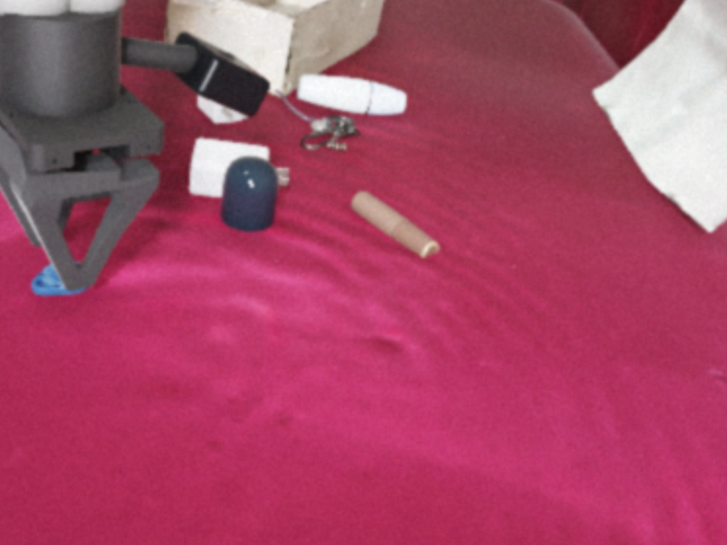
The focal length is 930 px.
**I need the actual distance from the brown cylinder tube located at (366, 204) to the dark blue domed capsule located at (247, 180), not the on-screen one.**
approximately 8.8 cm

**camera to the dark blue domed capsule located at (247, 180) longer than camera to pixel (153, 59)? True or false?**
true

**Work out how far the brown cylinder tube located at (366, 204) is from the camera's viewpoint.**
approximately 62.3 cm

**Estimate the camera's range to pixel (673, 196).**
approximately 70.9 cm

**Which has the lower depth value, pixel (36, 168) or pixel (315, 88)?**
pixel (36, 168)

